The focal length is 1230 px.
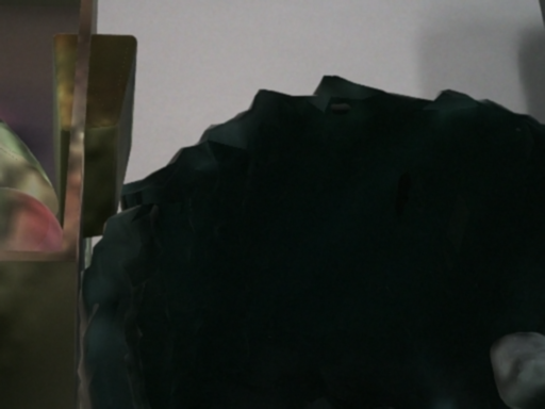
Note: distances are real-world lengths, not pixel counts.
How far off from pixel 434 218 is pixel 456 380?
0.078 m

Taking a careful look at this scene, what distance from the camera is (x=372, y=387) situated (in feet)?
1.765

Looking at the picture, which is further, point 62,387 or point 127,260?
point 62,387

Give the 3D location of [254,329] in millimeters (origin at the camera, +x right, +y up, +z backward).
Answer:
(-8, -54, -535)

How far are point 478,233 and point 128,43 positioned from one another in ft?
0.545

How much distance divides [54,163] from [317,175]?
127 millimetres

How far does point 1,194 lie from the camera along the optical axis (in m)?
0.441

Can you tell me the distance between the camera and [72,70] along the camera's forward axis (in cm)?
50.1

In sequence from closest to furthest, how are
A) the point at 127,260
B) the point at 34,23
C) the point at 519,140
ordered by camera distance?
the point at 127,260 → the point at 519,140 → the point at 34,23

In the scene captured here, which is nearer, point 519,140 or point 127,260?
point 127,260

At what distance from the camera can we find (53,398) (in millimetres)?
473

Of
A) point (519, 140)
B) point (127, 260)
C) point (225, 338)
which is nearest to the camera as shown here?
point (127, 260)

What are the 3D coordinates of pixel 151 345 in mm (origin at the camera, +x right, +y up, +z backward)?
(-44, -52, -453)

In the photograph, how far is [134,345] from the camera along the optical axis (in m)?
0.420

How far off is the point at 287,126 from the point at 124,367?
0.441 feet

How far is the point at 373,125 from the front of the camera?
48.3 centimetres

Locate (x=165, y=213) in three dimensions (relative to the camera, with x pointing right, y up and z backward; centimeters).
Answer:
(-3.7, -0.3, -43.1)

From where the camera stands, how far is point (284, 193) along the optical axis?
0.492 metres

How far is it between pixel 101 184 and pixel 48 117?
0.089 metres

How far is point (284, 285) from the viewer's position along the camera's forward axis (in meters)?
0.523

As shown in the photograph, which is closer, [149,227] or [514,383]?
[149,227]

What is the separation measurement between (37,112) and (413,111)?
7.58 inches

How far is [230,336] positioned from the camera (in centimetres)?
51.8
